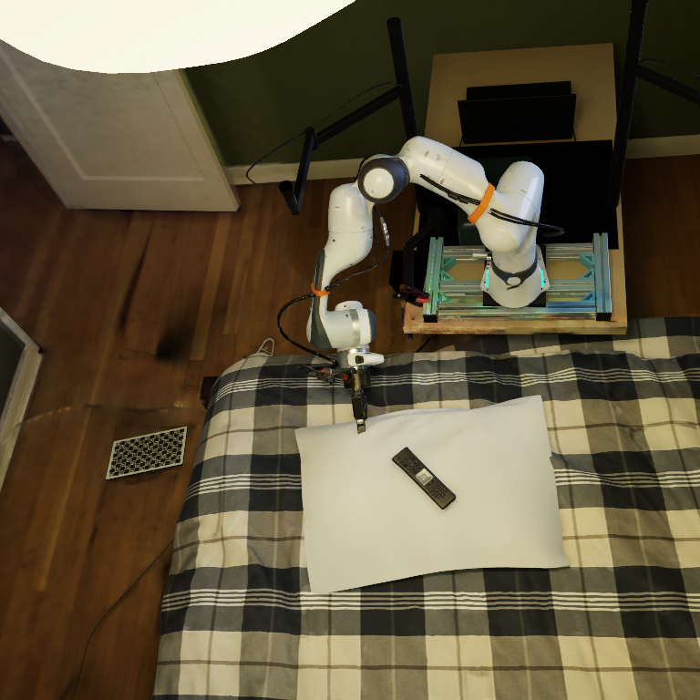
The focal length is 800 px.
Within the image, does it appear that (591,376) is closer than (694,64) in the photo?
Yes

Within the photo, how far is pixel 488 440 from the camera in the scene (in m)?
2.055

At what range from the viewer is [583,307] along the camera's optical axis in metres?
2.176

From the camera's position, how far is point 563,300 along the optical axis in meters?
2.231

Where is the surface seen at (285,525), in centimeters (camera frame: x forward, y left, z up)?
(210.4, 16.8, -45.9)

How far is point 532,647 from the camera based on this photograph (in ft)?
6.075

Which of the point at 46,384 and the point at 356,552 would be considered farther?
the point at 46,384

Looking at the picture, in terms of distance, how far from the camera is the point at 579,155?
2491 millimetres

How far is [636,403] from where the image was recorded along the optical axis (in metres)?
2.131

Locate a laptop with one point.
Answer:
[534, 112]

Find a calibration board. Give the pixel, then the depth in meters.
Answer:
(135,458), 3.010 meters

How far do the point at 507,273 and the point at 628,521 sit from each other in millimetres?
687

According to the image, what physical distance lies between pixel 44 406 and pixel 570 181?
7.259ft

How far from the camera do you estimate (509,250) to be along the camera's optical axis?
189.8cm

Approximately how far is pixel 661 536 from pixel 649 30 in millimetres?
1868

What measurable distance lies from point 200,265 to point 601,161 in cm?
177.8

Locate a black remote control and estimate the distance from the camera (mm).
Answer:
(417, 474), 1991 mm

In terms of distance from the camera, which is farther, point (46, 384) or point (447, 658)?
point (46, 384)

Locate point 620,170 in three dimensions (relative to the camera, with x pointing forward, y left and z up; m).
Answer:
(2.234, -0.751, 0.498)

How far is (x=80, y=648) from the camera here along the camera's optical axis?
2715 millimetres

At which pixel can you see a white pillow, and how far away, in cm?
(484, 446), 204.6 cm
